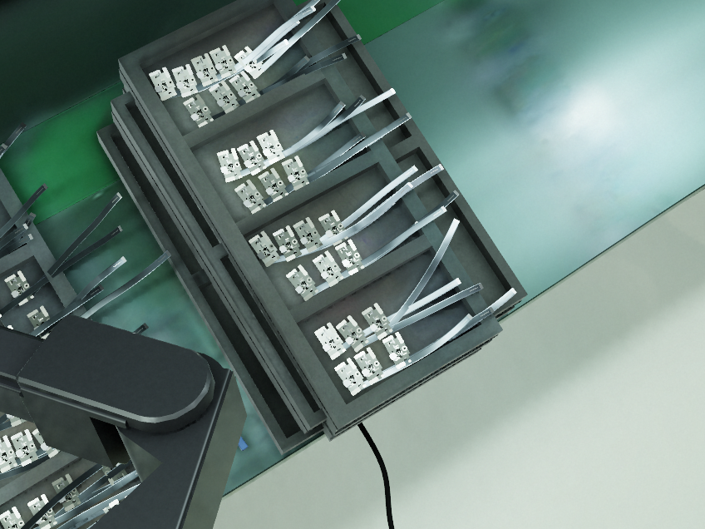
### is the camera less than 0.9 m away from the circuit board at 267,251
no

### Is the camera more than 0.5 m away from the dark grey tray at 40,482?
yes

### Where along the depth axis is point 327,257, counting from the camera?
Somewhere near 1.27 m.

### How far from the camera would you say point 206,160 is?
Depth: 1.29 m.

### What distance is point 259,93 from the camera at?
Somewhere near 1.31 m.

### Distance of point 242,177 from the lens?
Approximately 1.29 m.

### Could you estimate how far point 304,71 is from the camera?
Roughly 1.31 m.

### How far would I have to move to get from the circuit board at 267,251 to the dark grey tray at 40,482 in a straight line?
Around 0.36 m, point to point.

